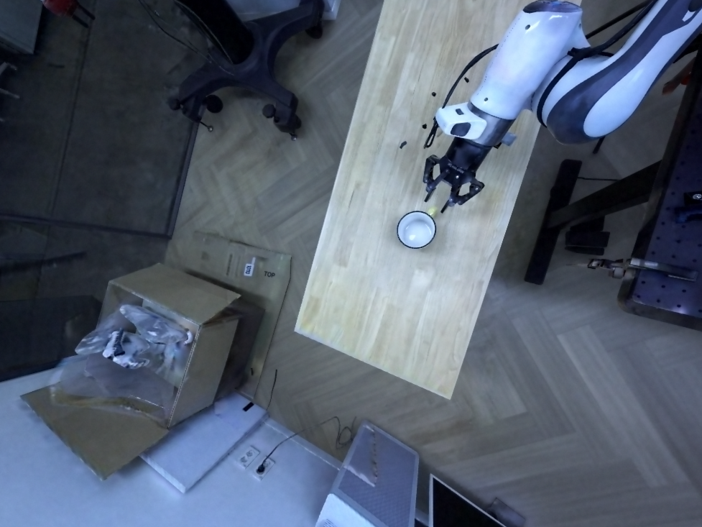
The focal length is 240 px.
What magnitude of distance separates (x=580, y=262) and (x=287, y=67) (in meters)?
2.108

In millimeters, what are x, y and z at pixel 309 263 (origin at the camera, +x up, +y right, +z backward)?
(1, -276, -1570)

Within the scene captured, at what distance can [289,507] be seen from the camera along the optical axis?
45.64 inches

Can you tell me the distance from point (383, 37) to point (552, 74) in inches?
23.06

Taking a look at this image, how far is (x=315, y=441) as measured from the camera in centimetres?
153.0

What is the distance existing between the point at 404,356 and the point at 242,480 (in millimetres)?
1215

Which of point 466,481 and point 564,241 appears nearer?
point 564,241

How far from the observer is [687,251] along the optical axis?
450mm

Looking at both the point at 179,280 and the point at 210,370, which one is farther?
the point at 179,280

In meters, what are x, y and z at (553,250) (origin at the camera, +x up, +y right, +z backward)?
(0.062, 0.958, -1.119)

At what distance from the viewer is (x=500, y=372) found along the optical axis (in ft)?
3.965

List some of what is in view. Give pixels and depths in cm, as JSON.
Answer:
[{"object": "yellow mug", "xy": [408, 229], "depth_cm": 68.2}, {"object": "open carton", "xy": [112, 398], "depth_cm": 134.2}, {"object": "flattened carton", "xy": [229, 258], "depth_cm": 176.9}, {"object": "flat white box", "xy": [216, 422], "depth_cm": 145.0}]

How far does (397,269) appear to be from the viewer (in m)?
0.700

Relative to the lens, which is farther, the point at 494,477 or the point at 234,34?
the point at 234,34

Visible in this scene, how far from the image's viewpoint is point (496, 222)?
621mm

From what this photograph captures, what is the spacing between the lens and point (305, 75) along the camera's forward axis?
5.284ft

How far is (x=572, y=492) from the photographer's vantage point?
1105 mm

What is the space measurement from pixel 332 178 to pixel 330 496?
1.582m
